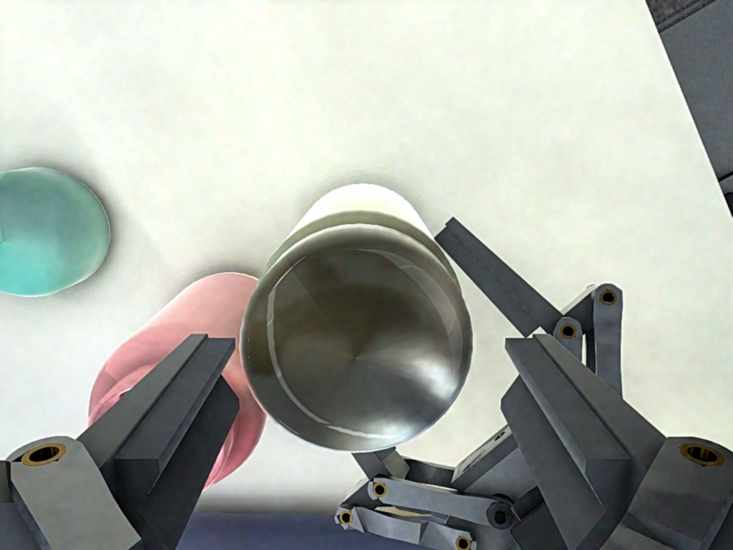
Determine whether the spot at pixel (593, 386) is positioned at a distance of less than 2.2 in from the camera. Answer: no
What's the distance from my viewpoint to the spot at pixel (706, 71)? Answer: Maybe 64.8 cm.
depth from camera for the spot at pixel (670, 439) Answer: About 8.6 cm from the camera.
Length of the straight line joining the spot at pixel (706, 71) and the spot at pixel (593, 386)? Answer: They're about 69.6 cm apart.
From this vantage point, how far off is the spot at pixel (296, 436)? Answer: About 16.5 cm from the camera.
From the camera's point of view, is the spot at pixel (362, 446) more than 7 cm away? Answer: yes
